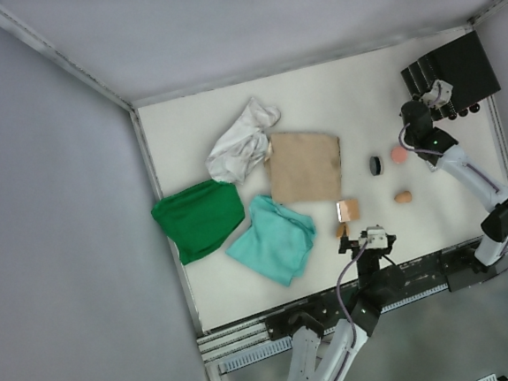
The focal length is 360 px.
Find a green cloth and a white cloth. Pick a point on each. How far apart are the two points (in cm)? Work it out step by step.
Green cloth: at (210, 216), depth ≈ 108.9 cm
White cloth: at (249, 135), depth ≈ 110.3 cm
Offset across the image ≈ 26.9 cm
Depth offset = 110.3 − 108.9 = 1.4 cm
Straight-line distance = √(offset across the image² + depth offset²) = √(26.9² + 1.4²) = 26.9 cm
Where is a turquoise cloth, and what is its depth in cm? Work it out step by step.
Position in the image: (285, 251)
Edge pixels: (259, 273), (291, 209)
Apparent size = √((291 − 259)² + (273 − 209)²) = 72 px
Actual size ≈ 21.8 cm
Distance = focal length × actual size / apparent size = 360 × 21.8 / 72 = 109.0 cm
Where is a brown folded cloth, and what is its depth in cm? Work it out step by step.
Position in the image: (300, 170)
Edge pixels: (265, 168), (340, 165)
Apparent size = √((340 − 265)² + (168 − 165)²) = 75 px
Actual size ≈ 24.0 cm
Distance = focal length × actual size / apparent size = 360 × 24.0 / 75 = 115.2 cm
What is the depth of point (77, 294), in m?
0.522
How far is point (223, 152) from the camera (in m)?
1.067
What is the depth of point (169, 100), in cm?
109.6
